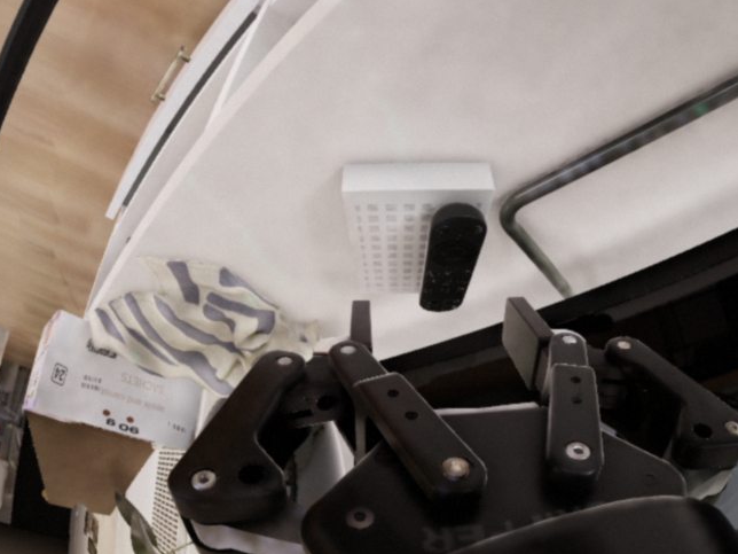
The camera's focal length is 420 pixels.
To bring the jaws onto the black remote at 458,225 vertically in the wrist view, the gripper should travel 0.022 metres up.
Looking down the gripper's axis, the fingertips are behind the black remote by 0.068 metres.
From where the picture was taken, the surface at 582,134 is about 0.208 metres away.
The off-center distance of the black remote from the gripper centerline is 0.021 metres to the right.
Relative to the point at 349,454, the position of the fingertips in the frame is higher.
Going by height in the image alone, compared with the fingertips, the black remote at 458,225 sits higher.
